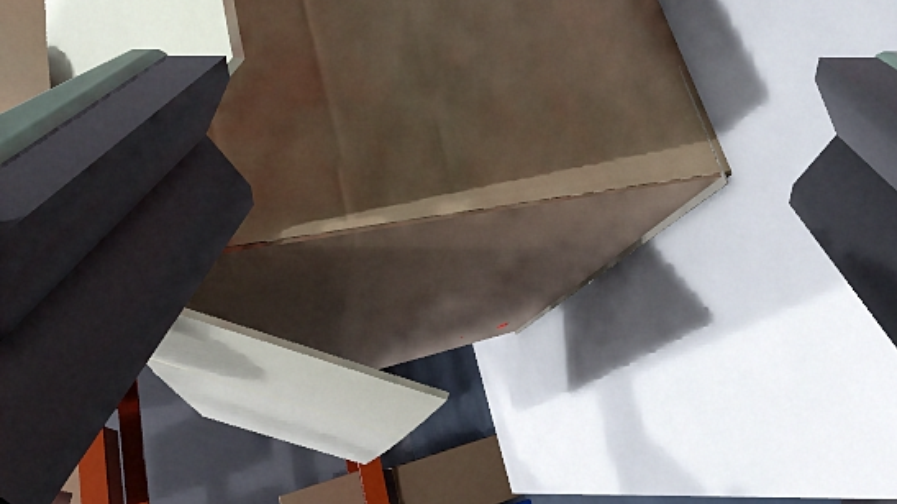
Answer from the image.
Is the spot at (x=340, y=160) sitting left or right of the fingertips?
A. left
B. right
A
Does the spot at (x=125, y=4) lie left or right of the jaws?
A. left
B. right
A
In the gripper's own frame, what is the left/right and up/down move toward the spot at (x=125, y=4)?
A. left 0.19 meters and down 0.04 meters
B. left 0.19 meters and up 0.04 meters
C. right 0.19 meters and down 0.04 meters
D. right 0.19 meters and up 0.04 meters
A
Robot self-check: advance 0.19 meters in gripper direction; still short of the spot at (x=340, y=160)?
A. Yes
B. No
A
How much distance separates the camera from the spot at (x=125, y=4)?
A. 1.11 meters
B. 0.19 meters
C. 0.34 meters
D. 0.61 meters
C
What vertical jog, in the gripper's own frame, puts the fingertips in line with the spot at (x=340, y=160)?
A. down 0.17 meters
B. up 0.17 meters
A
